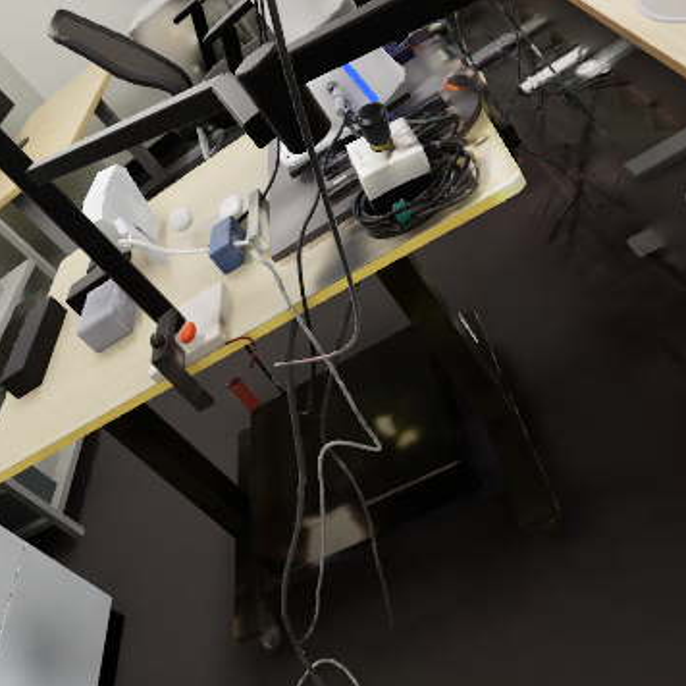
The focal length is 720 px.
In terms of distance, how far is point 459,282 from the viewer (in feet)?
6.578

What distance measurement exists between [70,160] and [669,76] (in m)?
1.881

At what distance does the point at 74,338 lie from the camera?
123.3 centimetres

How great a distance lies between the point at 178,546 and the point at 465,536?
2.780 feet

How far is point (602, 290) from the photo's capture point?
170.0cm

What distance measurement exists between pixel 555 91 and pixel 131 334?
1729 millimetres

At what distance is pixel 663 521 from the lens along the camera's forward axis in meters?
1.275

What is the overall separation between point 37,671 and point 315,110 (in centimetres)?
150.9

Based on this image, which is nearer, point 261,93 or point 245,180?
point 261,93

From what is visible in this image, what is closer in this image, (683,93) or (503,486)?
(503,486)

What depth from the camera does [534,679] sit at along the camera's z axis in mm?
1214

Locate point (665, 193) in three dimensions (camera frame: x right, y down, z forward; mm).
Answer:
(760, -356, 1793)

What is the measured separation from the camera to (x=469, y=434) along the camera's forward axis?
1.474m

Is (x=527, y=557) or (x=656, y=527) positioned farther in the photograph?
(x=527, y=557)

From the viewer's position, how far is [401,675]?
4.396ft

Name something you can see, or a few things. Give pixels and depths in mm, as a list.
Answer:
- black power brick (37,332): 1225 mm
- small blue box (218,253): 1030 mm

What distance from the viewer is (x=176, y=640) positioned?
5.580ft

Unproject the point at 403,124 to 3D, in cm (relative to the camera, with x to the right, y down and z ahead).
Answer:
(6.8, -25.3, 84.2)
